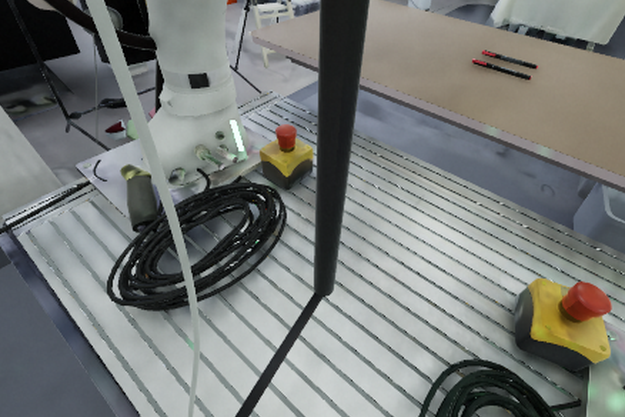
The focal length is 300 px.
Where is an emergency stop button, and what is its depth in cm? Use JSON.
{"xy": [568, 326], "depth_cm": 35.3}
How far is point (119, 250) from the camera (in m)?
0.459
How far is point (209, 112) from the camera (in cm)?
52.1
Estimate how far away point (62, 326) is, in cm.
38.5
